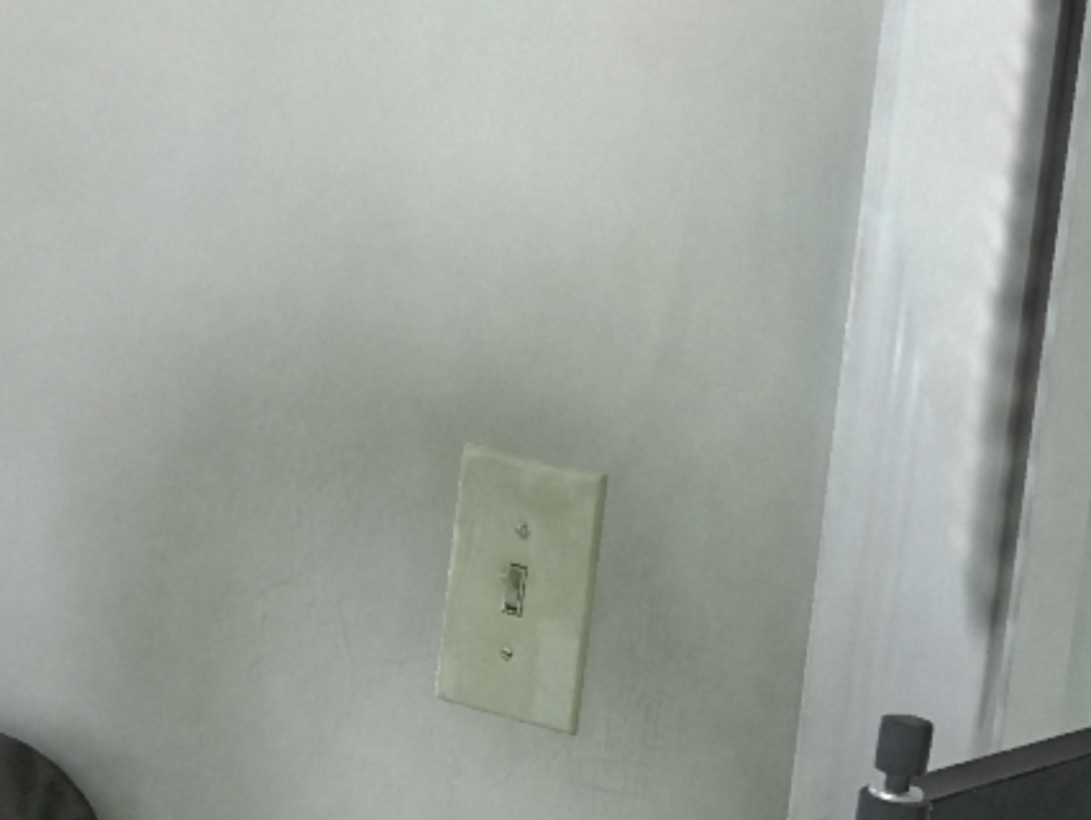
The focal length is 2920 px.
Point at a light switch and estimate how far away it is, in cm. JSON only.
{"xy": [544, 670], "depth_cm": 137.8}
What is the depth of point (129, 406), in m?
1.489
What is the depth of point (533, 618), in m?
1.379
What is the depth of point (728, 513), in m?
1.333
